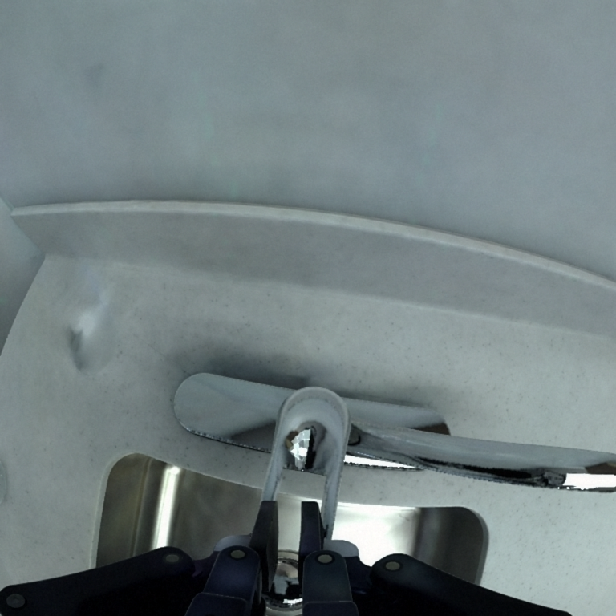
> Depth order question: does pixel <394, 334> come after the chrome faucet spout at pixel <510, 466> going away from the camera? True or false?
true
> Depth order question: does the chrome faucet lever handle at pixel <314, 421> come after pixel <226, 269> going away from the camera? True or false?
false
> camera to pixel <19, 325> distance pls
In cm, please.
29.3 cm
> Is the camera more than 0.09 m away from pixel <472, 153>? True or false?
true
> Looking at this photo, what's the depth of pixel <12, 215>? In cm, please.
25.9 cm
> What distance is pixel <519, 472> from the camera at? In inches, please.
4.8 in
